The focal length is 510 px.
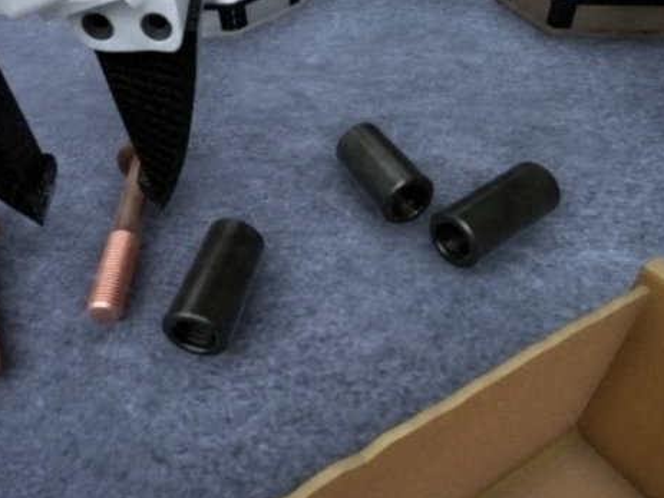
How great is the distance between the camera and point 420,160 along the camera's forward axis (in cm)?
19.3

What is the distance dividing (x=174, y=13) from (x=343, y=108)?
0.450ft

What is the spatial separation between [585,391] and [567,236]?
72mm

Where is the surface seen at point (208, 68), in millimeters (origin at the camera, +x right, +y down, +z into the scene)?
(-63, -93, 259)

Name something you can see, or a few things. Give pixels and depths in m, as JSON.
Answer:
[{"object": "dark sleeve", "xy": [207, 315], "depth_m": 0.122}, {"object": "copper bolt", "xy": [129, 215], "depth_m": 0.158}]

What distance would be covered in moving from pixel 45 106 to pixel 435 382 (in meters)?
0.224

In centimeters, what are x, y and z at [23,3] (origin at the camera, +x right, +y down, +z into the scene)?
(-4.9, -3.9, 7.8)

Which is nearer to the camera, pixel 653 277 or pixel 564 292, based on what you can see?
pixel 653 277

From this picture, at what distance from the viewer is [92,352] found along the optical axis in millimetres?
137

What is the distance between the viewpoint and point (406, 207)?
168 millimetres

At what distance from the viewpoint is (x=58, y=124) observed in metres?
0.228

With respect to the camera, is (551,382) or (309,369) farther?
(309,369)

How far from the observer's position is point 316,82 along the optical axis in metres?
0.241

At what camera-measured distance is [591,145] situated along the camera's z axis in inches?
7.61

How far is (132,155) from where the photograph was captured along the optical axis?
0.177m

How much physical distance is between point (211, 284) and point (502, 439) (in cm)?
7.4

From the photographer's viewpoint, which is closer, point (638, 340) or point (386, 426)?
point (638, 340)

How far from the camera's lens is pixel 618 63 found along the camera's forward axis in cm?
23.6
